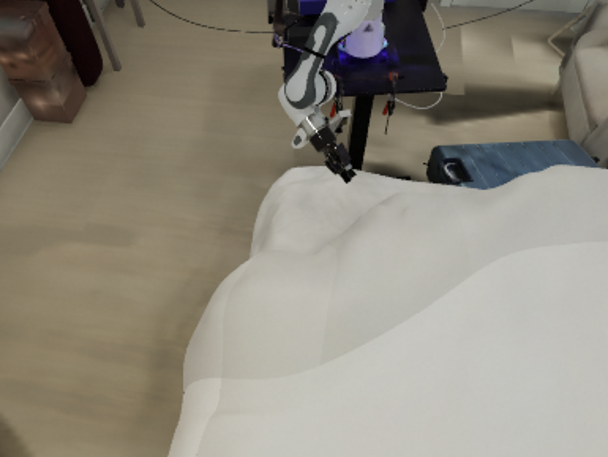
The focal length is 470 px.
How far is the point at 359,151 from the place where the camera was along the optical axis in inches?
85.32

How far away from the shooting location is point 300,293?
122.5 centimetres

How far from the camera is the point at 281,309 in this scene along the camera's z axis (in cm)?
121.1

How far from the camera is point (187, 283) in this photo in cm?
217.6

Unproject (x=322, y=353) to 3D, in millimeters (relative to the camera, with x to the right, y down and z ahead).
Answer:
(42, 316, 1195)

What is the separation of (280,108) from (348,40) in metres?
1.089

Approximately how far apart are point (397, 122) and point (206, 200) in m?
1.193

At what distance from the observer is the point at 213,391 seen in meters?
1.228

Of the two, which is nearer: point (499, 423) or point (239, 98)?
point (499, 423)

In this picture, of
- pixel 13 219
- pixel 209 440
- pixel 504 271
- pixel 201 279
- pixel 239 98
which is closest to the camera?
pixel 209 440

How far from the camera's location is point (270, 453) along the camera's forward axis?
110.0 centimetres

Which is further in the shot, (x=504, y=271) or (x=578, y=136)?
(x=578, y=136)

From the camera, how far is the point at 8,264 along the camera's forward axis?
7.262 feet

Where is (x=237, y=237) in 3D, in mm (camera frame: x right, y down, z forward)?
(-340, 48, 2324)

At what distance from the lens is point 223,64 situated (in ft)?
10.095

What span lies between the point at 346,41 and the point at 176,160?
4.019 feet

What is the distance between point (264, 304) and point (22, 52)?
2.075 metres
